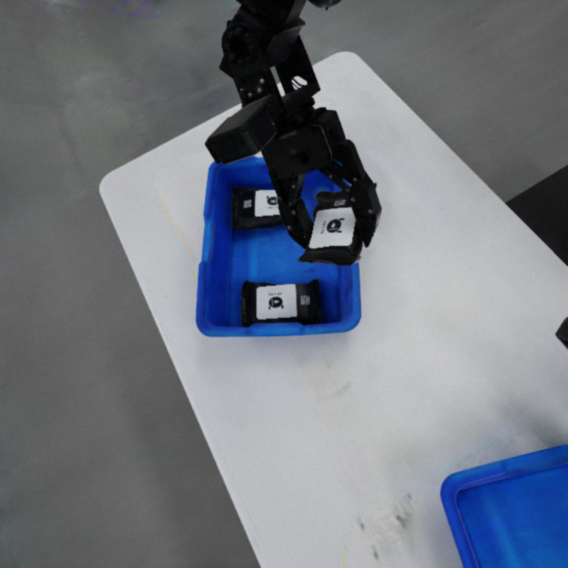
the black packet at pixel [331, 229] camera distance (centimeters): 49.7
camera-to-point at [201, 328] distance (centimeters): 58.4
deeper object, the point at [177, 538] vs the point at [111, 231]: point at [111, 231]
farther object (the point at [142, 332] | the point at [477, 195]): point at [142, 332]
deeper object, the point at [439, 28] vs the point at [358, 336]: point at [439, 28]
the point at [177, 538] to the black packet at pixel [331, 229] dist (centimeters): 117.9
true distance the point at [201, 328] to the point at [358, 336] (centimeters): 24.0
